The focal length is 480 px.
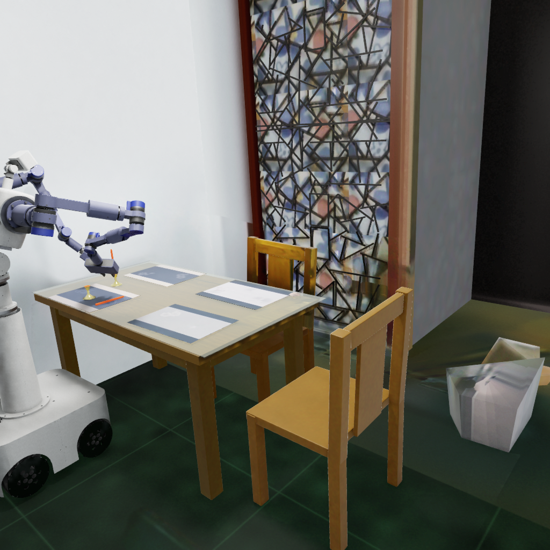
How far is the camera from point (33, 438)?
217.8 cm

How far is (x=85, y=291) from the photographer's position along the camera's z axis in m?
2.743

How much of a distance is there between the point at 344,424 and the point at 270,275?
1.423 m

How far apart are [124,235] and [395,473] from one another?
5.327 ft

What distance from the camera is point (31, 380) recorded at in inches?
92.01

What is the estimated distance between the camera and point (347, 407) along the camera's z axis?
1.662 meters

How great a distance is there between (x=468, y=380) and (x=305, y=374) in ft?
2.901

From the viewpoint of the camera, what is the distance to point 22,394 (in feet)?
7.562

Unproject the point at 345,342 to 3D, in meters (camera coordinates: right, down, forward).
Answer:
(0.227, 0.220, 1.548)

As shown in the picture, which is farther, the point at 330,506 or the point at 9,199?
the point at 9,199

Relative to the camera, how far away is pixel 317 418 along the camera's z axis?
1.929 metres

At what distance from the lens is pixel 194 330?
210.9cm

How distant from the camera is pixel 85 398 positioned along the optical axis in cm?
242.9

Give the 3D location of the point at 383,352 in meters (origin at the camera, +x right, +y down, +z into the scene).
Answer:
(0.421, 0.298, 1.849)

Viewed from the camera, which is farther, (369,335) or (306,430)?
(306,430)

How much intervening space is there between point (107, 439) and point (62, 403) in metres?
0.303

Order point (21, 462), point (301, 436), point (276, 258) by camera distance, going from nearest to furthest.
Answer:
point (301, 436), point (21, 462), point (276, 258)
